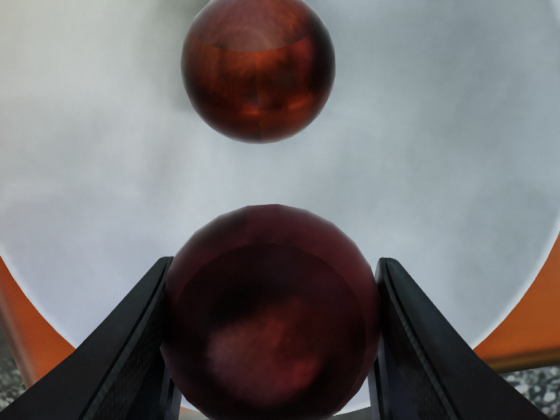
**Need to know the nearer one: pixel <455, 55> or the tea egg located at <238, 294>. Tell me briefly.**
Should be the tea egg located at <238, 294>.

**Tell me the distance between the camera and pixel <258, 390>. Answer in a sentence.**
It's 3.1 inches away.

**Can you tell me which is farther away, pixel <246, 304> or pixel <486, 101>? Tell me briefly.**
Looks like pixel <486, 101>.

